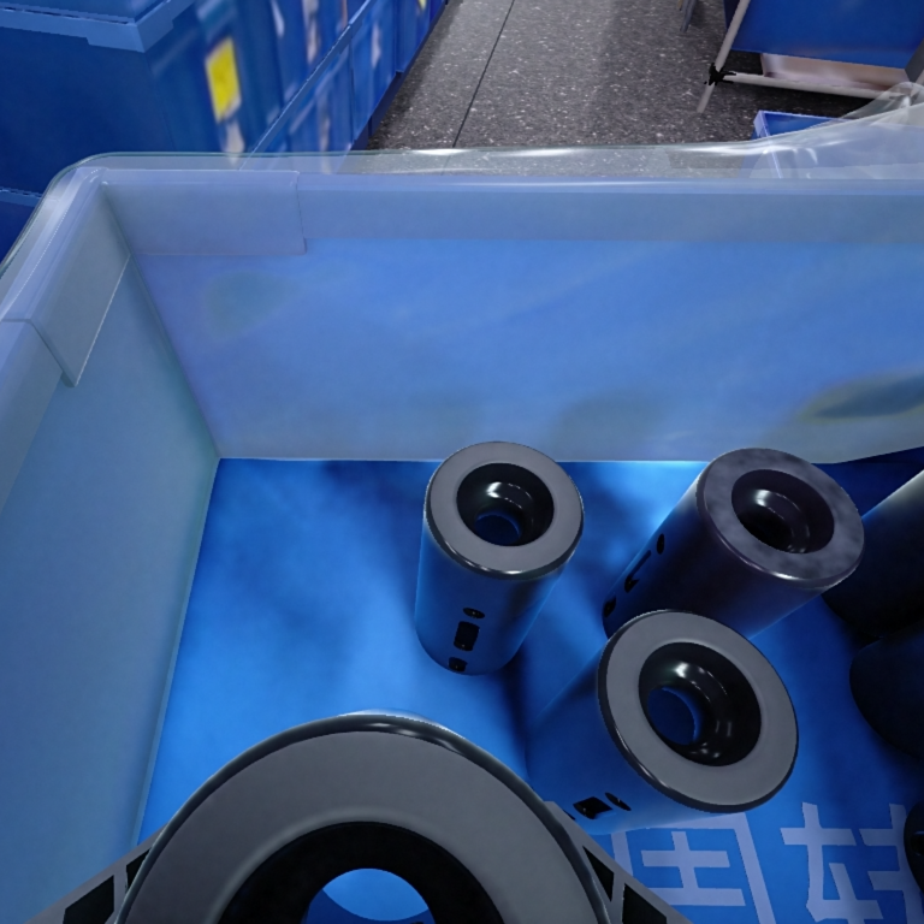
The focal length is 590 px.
- lateral offset of the black tube @ (788, 535) from the gripper fingers, in cm? Roughly is fine. Use a full sentence.
- The arm's lateral step to align the jaws with the black tube @ (788, 535) is 14 centimeters right.
- Depth estimate for the black tube @ (788, 535), please. (in cm) Roughly is fine. Use a full sentence.
- In this image, the depth of the black tube @ (788, 535) is roughly 20 centimeters.
